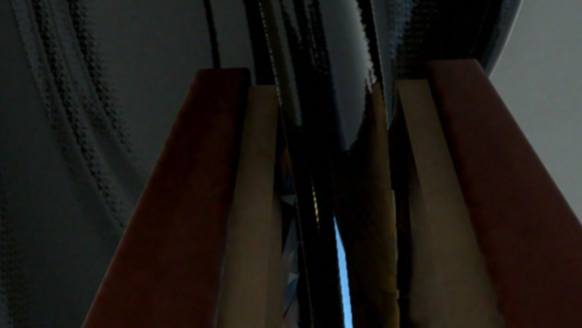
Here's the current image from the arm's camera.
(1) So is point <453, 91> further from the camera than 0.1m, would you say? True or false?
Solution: False.
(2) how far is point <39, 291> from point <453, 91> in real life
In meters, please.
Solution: ~0.120m.
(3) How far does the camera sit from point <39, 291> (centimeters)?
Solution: ~16.7cm.
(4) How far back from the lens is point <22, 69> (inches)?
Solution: ~6.4in.
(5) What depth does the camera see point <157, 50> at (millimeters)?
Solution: ~117mm.
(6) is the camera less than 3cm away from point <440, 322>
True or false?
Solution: False.
